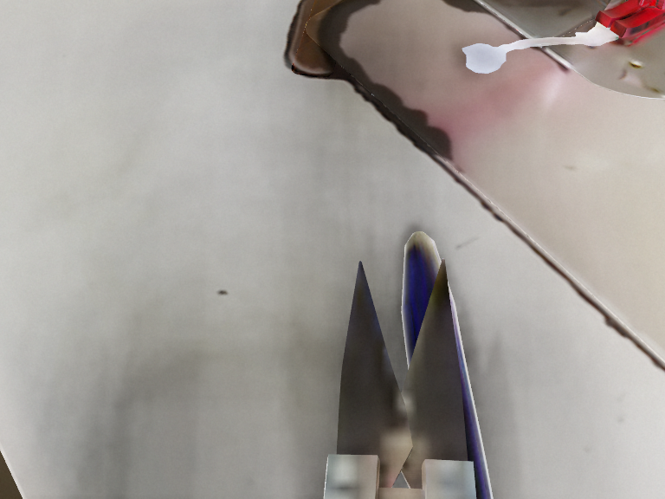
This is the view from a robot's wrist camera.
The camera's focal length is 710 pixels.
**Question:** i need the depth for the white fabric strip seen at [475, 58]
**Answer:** 18.7 centimetres

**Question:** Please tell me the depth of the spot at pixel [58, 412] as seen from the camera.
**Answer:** 15.5 centimetres

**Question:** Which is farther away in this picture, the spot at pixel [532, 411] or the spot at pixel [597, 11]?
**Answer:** the spot at pixel [597, 11]

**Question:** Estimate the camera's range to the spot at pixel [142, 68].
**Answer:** 21.7 centimetres

